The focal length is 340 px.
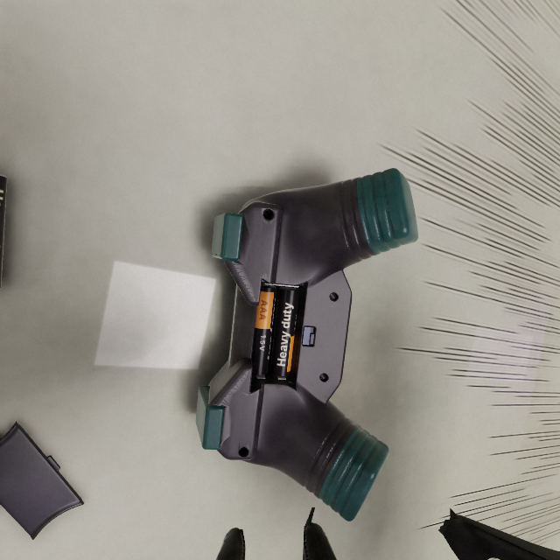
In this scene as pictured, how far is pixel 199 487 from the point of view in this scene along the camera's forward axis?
0.185m

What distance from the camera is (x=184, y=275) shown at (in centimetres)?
16.8

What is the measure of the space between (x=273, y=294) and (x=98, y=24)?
0.136 m

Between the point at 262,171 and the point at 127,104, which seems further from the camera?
the point at 262,171

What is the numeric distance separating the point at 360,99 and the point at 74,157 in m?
0.161

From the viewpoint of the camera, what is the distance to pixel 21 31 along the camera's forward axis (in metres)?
0.129

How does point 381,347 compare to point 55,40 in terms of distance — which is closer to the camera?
point 55,40

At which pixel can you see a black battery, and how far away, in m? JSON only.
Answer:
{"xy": [263, 326], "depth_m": 0.160}

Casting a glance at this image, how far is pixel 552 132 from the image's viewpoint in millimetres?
309

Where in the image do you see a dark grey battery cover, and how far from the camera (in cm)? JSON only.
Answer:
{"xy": [46, 496], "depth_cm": 14.8}

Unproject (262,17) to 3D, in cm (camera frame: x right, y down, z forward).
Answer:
(-0.9, -13.4, 17.2)

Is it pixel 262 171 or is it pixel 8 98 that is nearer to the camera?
pixel 8 98

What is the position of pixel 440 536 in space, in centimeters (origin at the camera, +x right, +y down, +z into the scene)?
(14.1, 22.6, 29.7)

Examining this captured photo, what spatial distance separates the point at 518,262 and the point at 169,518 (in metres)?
0.335

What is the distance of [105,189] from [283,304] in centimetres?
9.5

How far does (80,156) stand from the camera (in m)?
0.143

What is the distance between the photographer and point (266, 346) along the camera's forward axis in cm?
16.2

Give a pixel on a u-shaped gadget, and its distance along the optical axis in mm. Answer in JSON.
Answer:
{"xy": [271, 427], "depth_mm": 160}

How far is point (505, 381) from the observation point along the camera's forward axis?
0.318m

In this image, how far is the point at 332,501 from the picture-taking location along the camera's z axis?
152 mm
